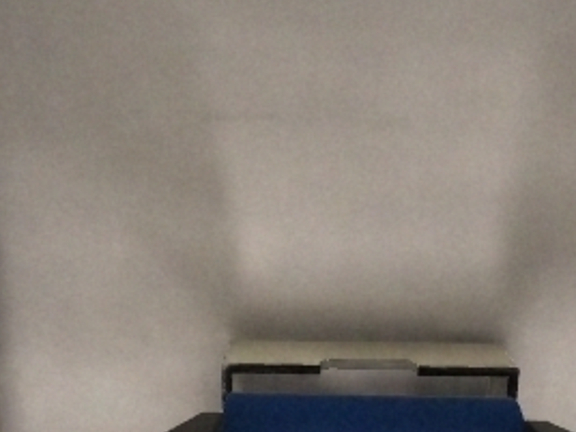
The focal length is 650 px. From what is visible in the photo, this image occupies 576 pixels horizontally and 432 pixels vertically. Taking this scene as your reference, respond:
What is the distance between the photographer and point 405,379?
129 millimetres

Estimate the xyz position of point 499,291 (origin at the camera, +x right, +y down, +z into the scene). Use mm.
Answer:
(42, 15, 126)

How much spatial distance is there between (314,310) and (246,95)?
4.3 cm

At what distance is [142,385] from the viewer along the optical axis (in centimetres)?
13.3

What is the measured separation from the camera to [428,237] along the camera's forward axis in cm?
12.5

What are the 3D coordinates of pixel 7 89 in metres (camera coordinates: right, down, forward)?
(-0.052, -0.023, 0.125)

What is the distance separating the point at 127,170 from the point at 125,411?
50 mm

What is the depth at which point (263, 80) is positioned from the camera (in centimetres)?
12.2

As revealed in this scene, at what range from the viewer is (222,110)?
124 mm

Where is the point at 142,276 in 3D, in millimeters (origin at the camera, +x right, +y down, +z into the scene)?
(-29, 12, 129)

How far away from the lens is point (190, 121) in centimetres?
12.4

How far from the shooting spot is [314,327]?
0.423ft

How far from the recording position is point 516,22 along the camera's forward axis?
11.8 cm

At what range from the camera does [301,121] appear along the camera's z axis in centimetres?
12.3
